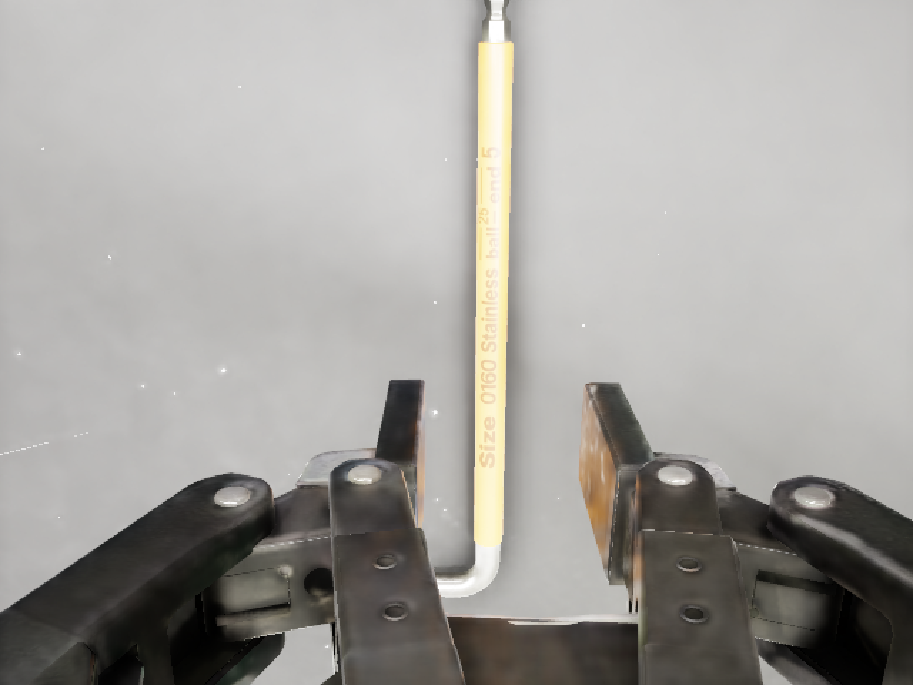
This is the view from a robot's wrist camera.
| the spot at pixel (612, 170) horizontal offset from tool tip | 0.028m right |
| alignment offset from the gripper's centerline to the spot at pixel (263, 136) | 0.055m left, 0.050m up |
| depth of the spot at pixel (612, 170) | 0.215m |
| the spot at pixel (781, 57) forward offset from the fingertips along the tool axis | 0.054m |
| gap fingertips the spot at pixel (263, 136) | 0.092m |
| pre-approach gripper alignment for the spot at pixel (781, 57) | 0.066m right, 0.068m up |
